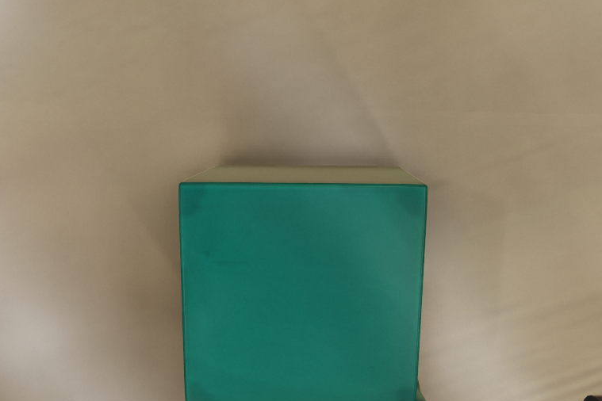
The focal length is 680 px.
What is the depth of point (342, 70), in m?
0.16
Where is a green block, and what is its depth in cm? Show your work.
Pixel: (321, 315)
Edges: (181, 291), (422, 291)
Span in the image = 422 - 181 = 241 px
True span ≈ 4.4 cm
Depth = focal length * true span / span in the image = 680 * 4.4 / 241 = 12.4 cm
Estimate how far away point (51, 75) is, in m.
0.16
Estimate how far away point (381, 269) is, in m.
0.12
